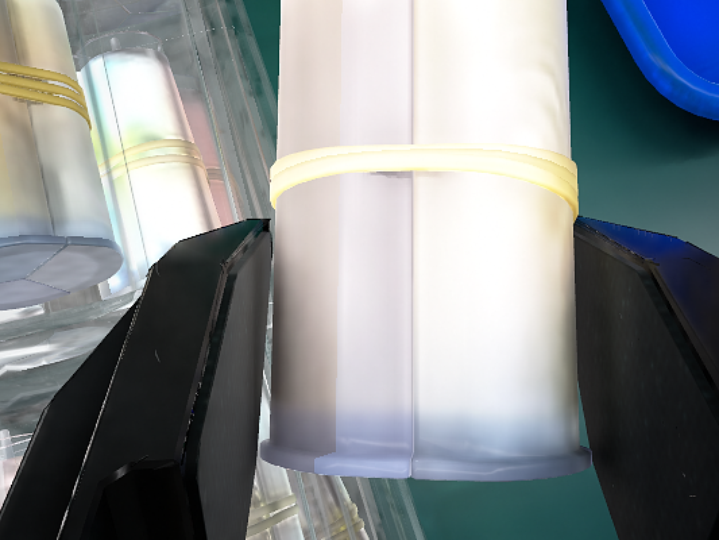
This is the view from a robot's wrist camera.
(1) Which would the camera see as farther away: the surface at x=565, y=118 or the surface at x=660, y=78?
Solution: the surface at x=660, y=78
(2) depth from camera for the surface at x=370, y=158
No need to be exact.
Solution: ~9 cm
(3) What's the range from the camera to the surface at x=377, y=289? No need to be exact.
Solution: ~9 cm
